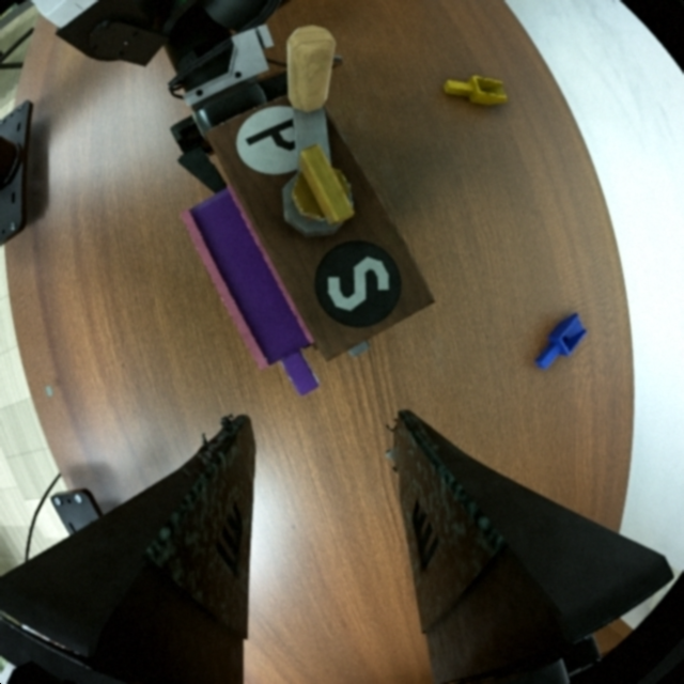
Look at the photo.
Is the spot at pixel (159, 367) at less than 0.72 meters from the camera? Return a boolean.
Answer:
True
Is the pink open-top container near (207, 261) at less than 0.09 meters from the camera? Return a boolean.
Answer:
False
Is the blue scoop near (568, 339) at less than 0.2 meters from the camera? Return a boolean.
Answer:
False
